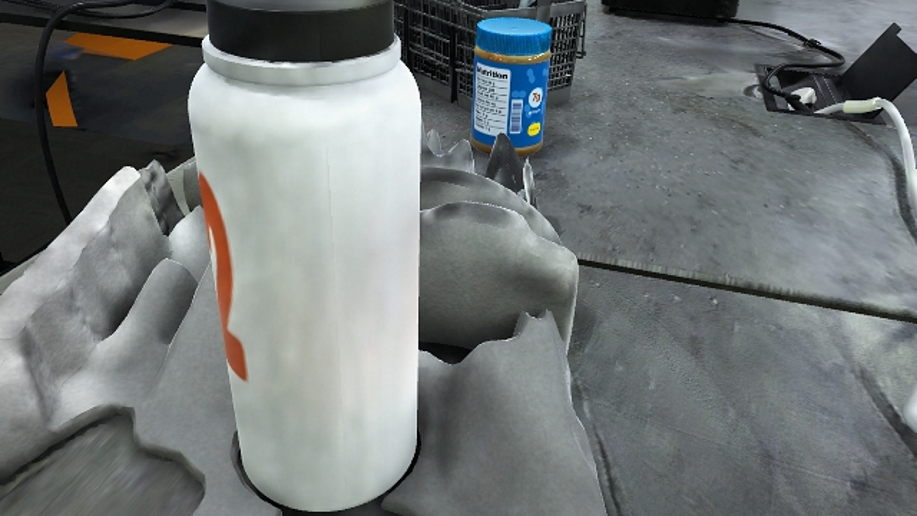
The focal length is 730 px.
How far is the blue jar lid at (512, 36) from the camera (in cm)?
69.1
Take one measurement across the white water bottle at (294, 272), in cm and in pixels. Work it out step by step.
Actual size ≈ 8.5 cm
Edge pixels: (213, 273), (418, 271)
Size in pixels = √((418 - 213)² + (273 - 271)²) = 205 px
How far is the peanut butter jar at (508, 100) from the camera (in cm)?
73.0
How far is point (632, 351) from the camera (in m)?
0.483
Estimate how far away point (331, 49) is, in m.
0.253
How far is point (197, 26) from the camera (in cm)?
114.4
